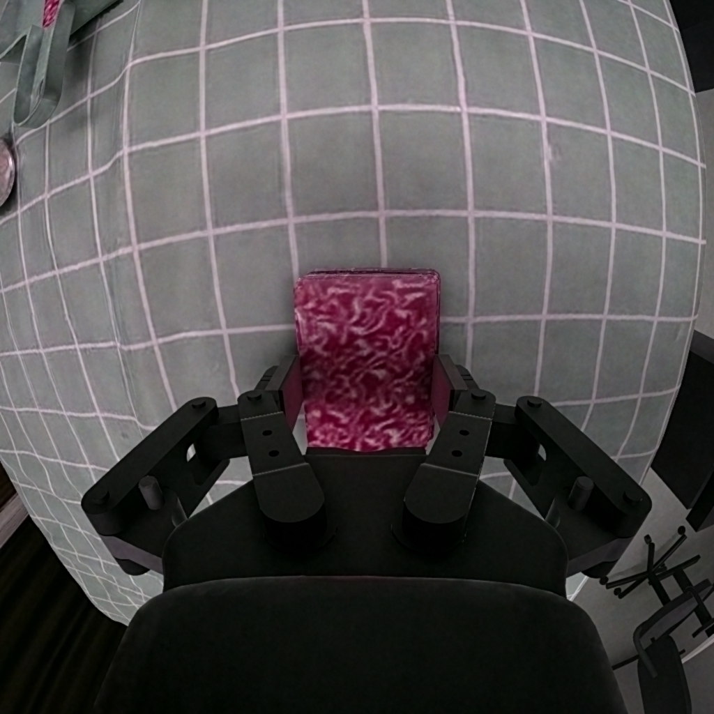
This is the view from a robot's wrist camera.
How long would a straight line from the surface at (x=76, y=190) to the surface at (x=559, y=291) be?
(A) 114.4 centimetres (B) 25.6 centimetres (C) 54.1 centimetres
B
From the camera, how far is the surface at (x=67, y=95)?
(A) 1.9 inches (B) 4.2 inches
B
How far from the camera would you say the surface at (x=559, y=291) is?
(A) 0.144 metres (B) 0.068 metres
A
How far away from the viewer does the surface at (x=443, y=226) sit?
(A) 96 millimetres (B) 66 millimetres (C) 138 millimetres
C
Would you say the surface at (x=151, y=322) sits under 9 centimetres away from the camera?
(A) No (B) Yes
A
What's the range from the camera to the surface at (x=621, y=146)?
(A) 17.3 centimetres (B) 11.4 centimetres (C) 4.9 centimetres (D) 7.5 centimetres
B
